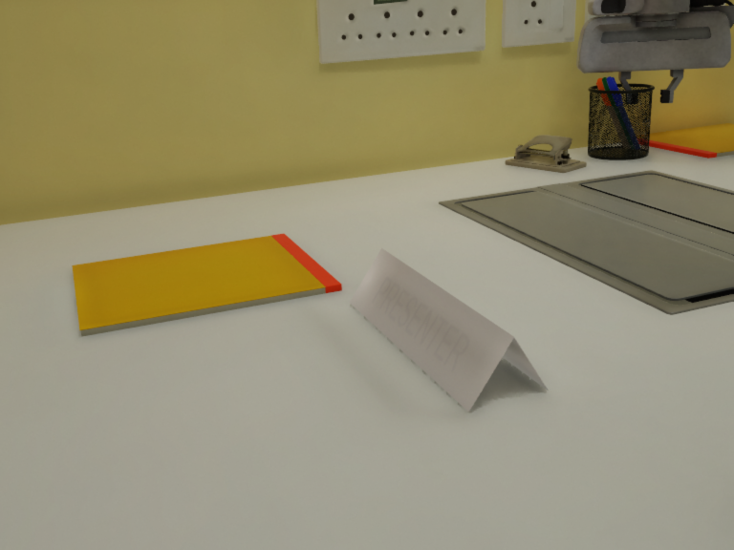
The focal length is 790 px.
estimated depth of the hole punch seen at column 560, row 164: 1067 mm
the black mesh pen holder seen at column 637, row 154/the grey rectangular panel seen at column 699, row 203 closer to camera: The grey rectangular panel
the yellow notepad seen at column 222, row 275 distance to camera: 710 mm
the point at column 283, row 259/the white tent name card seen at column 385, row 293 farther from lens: The point at column 283, row 259
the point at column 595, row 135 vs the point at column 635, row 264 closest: The point at column 635, row 264
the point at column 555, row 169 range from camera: 1063 mm
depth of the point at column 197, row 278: 706 mm
